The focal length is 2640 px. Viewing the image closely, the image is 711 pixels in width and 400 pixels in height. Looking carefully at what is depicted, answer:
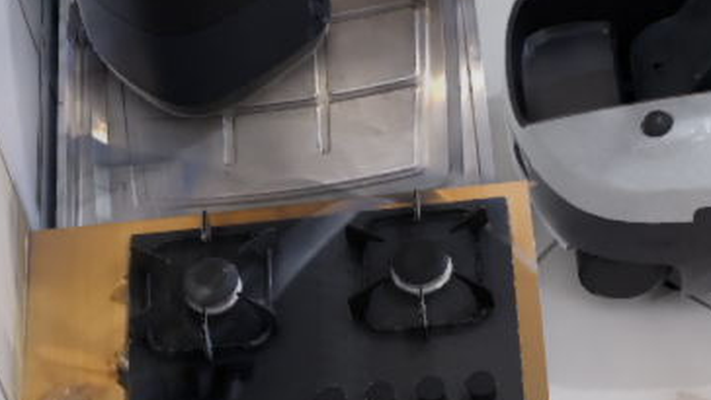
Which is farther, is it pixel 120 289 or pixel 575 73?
pixel 575 73

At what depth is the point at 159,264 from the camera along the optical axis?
10.014ft

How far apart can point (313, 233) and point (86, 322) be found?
0.918 feet

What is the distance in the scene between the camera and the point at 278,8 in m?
3.216

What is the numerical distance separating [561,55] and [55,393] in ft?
4.391

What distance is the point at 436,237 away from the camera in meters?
3.025

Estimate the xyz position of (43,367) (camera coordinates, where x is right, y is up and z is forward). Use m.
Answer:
(-0.352, -0.190, 2.988)

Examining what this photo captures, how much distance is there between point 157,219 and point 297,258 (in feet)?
0.612

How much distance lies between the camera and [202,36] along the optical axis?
3.162 m

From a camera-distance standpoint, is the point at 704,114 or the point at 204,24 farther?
the point at 704,114

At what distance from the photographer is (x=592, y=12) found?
13.314 feet

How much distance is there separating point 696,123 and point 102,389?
114.3 cm

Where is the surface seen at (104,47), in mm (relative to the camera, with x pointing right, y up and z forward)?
(-313, 190, 3291)

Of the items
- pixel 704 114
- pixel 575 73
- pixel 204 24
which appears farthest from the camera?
pixel 575 73

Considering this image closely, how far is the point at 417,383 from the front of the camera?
2.875 m

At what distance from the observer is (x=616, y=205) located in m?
3.780

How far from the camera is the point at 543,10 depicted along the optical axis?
4.045 metres

